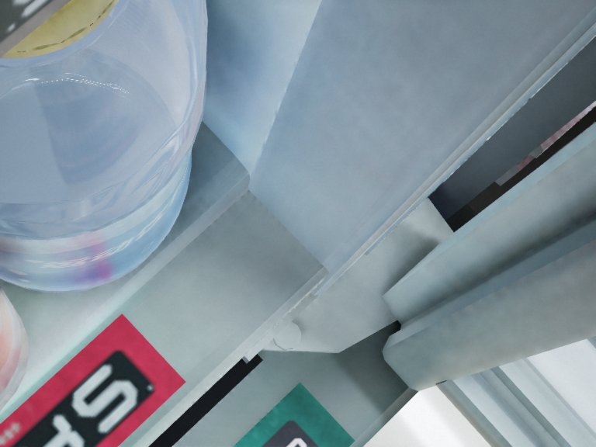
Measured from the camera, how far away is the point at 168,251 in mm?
389

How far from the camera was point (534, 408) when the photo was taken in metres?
0.404

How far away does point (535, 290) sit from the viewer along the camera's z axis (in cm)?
28.7

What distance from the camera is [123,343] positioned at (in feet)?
1.270

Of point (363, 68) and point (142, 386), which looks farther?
point (142, 386)

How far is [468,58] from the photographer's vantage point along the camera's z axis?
214 millimetres

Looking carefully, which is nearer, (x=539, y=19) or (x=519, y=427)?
(x=539, y=19)

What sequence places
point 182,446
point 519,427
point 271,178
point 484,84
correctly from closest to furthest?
point 484,84 < point 271,178 < point 519,427 < point 182,446

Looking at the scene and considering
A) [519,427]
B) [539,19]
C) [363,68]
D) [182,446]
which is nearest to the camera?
[539,19]

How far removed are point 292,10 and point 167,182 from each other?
4.8 cm

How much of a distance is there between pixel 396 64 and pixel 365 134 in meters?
0.043

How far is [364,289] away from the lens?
1.512 feet

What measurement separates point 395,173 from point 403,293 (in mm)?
151

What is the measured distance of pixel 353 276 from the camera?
46.1cm

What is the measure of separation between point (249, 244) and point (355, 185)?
0.091 metres

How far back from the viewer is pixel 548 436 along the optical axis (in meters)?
0.408

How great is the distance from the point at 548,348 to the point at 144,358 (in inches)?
5.12

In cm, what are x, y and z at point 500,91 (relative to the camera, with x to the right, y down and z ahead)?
(3.4, -2.2, 21.5)

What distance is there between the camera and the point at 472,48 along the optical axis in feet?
0.690

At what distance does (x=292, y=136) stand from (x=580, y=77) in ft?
0.263

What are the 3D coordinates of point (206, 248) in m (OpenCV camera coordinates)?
(-0.028, 0.008, 0.396)

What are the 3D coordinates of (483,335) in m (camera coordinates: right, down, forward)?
(0.049, 0.029, 0.342)

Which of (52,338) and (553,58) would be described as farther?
(52,338)
